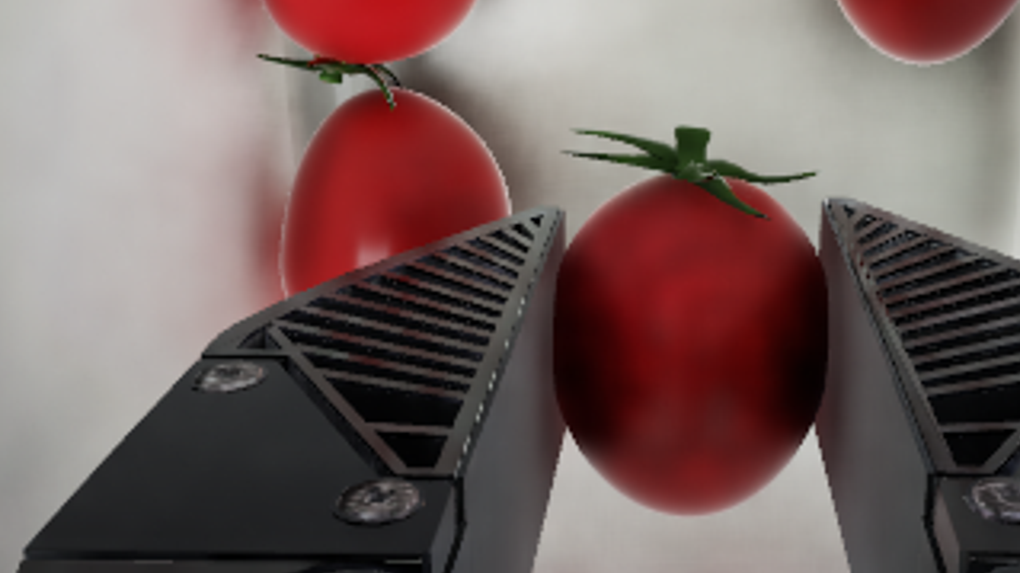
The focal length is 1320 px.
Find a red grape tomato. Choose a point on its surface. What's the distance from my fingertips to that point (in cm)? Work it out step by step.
Where the fingertips would meet: at (690, 314), depth ≈ 14.9 cm
Red grape tomato: at (727, 289), depth ≈ 12.8 cm
Ahead = object depth − fingertip depth = 12.8 − 14.9 = -2.1 cm
Right of the fingertips ≈ 0.4 cm
Down from the fingertips ≈ -0.6 cm
Straight-line distance = √(ahead² + right² + down²) = √((-2.1)² + 0.4² + (-0.6)²) = 2.2 cm
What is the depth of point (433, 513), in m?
0.08
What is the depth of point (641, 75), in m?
0.19
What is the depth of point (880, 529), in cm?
10.5
